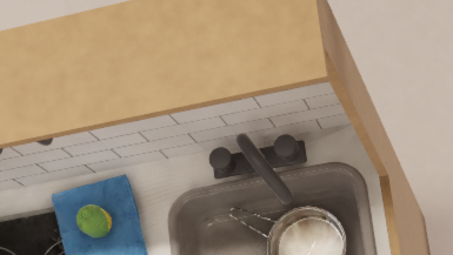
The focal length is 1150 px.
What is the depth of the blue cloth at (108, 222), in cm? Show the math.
True span ~ 10.3 cm
Edge pixels: (61, 234), (138, 215)
Span in pixels = sqrt((138 - 61)**2 + (234 - 215)**2) = 79 px
Distance from the camera = focal length * true span / span in pixels = 1150 * 10.3 / 79 = 149.9 cm
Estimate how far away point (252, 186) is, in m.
1.389
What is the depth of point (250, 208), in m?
1.440
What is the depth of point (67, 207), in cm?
145.0
